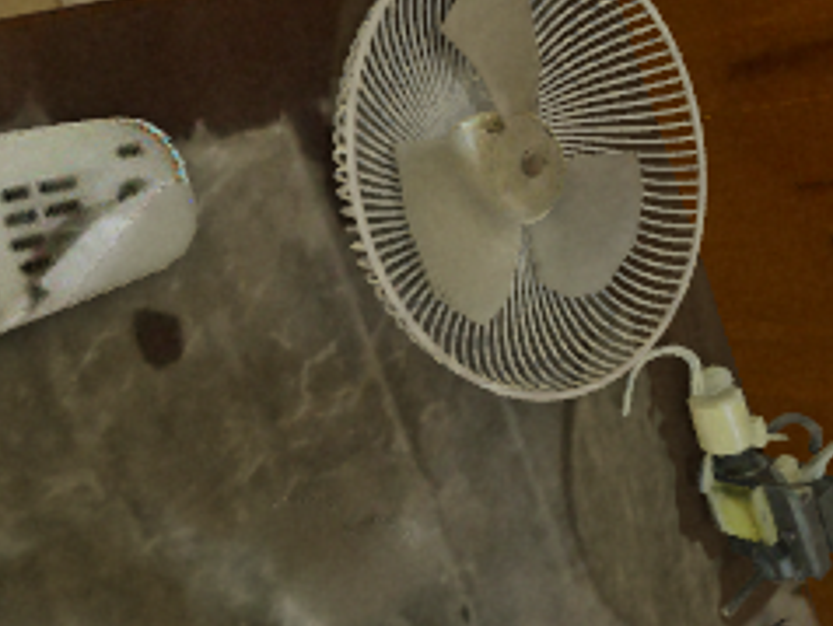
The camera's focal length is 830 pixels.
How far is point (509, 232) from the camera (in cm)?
35.8
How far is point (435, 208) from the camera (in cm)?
34.8
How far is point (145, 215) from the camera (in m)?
0.282
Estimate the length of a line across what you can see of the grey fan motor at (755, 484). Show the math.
True size ≈ 6.7 cm
Opposite edges: (707, 493), (822, 473)
Size in the image = √((822 − 707)² + (493 − 473)²) = 117 px
